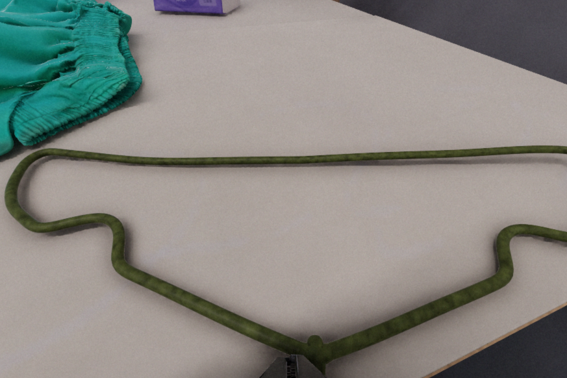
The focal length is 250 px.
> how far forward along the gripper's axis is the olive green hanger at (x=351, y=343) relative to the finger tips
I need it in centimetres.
about 0.6 centimetres
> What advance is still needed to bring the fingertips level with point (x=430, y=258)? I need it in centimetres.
about 3.1 centimetres
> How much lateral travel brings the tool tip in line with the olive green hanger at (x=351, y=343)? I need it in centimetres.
1.8 centimetres right
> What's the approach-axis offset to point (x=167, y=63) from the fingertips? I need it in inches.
about 7.3 inches
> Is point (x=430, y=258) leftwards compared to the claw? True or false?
false
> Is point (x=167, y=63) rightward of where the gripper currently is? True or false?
false
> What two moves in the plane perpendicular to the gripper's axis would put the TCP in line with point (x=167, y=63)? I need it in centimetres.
11.9 centimetres left, 14.7 centimetres up
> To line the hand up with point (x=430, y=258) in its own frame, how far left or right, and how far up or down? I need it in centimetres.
5.5 centimetres right, 1.6 centimetres up
